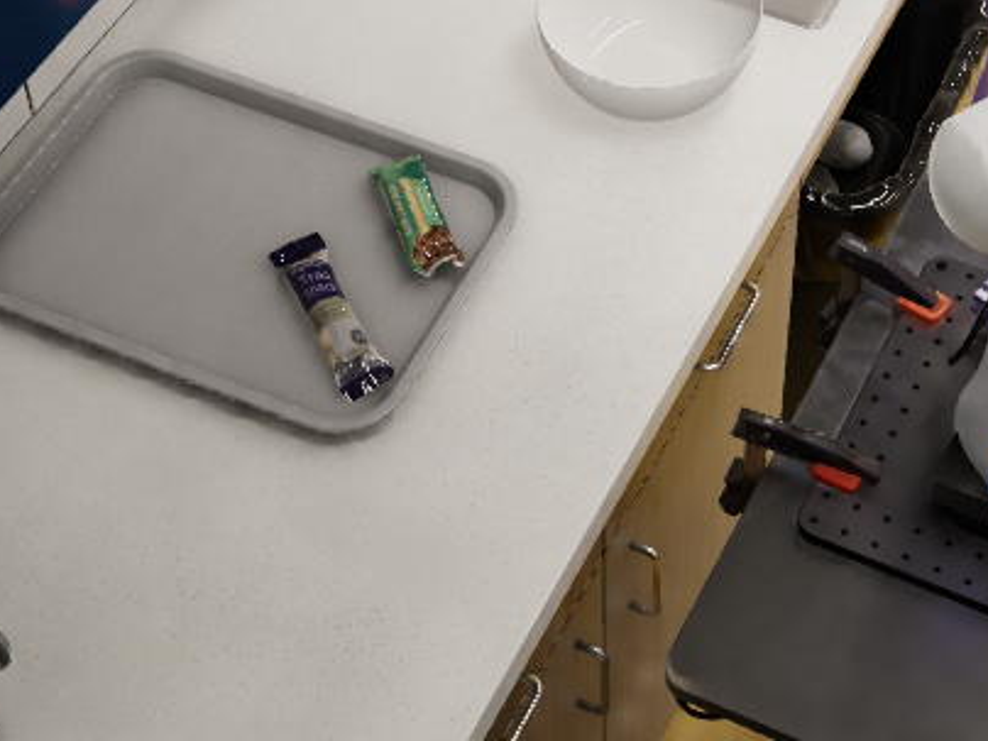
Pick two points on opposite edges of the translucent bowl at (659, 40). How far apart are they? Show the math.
Actual size ≈ 19.8 cm
Opposite edges: (538, 25), (760, 25)
Size in the image = 760 − 538 = 222 px
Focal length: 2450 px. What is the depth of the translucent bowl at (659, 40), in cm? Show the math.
Depth = focal length × actual size / size in the image = 2450 × 19.8 / 222 = 218.5 cm
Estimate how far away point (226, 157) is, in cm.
212.9
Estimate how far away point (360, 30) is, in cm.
224.5
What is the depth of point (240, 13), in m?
2.26
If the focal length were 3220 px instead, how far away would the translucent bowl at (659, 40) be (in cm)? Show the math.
Depth = focal length × actual size / size in the image = 3220 × 19.8 / 222 = 287.2 cm
